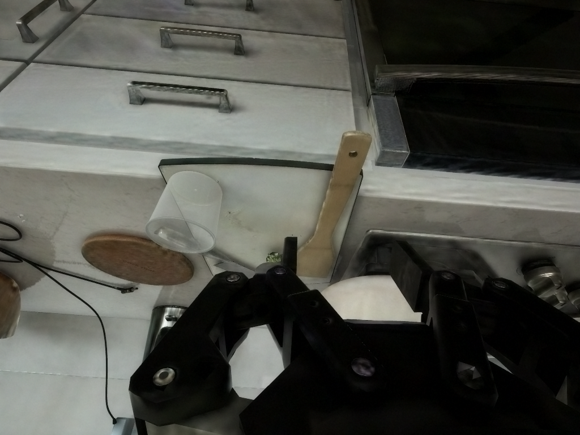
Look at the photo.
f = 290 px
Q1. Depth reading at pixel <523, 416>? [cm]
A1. 6.9 cm

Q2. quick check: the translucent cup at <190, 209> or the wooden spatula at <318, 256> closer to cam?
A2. the translucent cup

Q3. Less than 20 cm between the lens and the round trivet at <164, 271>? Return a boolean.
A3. false

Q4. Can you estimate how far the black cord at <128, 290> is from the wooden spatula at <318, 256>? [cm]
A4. 44.1 cm

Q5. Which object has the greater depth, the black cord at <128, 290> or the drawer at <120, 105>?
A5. the black cord

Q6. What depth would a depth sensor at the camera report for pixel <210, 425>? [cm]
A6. 7.1 cm

